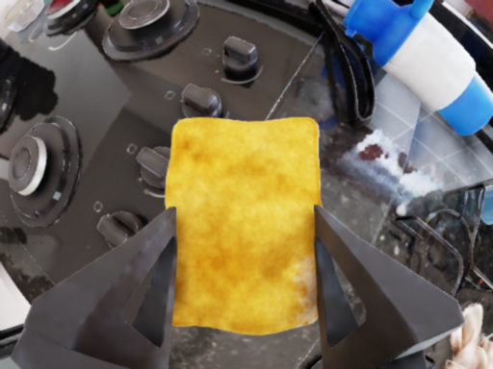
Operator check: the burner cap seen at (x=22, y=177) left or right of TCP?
left
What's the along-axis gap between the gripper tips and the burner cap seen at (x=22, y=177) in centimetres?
7.1
